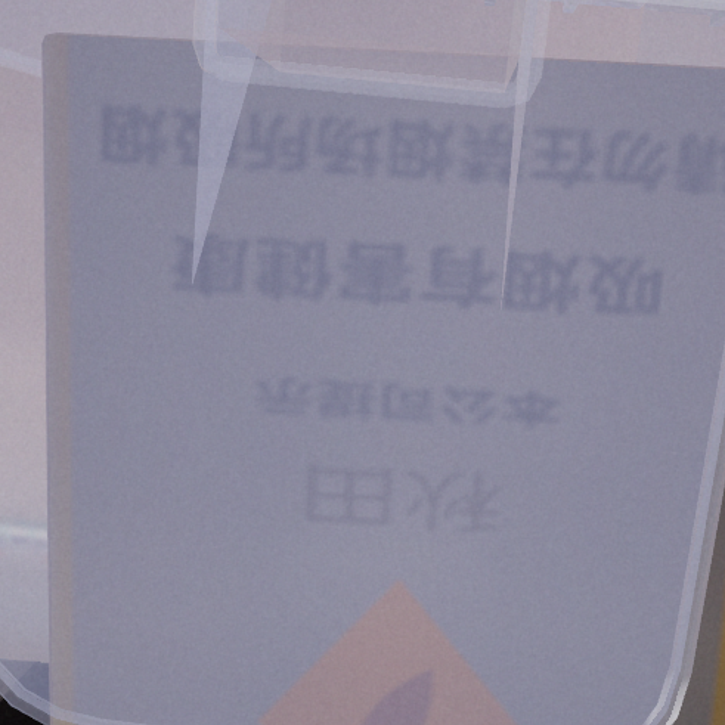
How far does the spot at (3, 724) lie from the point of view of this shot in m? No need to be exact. 0.07 m
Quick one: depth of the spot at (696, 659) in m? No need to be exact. 0.07 m
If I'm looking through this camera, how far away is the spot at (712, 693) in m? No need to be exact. 0.07 m
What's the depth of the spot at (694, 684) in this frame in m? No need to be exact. 0.07 m
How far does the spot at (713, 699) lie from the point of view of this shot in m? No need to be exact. 0.07 m
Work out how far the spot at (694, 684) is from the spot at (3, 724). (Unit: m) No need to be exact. 0.06 m
